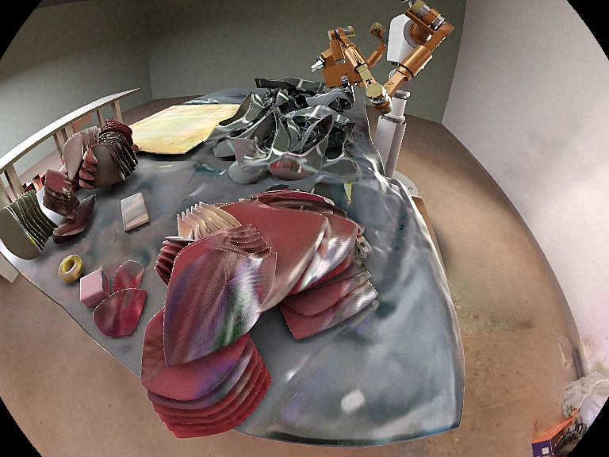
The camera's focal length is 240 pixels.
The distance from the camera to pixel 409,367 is 30.1cm.
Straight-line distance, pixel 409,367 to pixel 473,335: 116.3cm.
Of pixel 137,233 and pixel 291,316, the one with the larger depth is pixel 137,233.
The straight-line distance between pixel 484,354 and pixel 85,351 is 221.9cm.
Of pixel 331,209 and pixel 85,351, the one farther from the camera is pixel 85,351.
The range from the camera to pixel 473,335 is 104.1cm.
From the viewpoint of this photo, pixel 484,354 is 94.4cm away.
